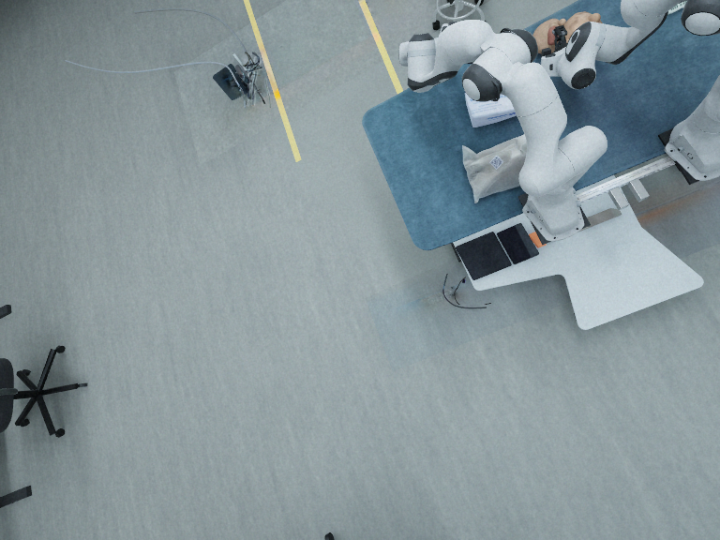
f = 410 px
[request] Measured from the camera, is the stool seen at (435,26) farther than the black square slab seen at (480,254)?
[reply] yes
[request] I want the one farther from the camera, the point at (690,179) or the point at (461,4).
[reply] the point at (461,4)
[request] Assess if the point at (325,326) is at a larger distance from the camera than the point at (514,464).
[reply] yes
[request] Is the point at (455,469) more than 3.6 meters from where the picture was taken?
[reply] no
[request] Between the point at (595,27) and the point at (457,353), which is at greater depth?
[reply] the point at (457,353)
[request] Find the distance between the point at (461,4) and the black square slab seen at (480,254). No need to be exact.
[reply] 1.5 meters
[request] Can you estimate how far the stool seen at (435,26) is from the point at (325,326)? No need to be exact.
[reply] 2.0 meters
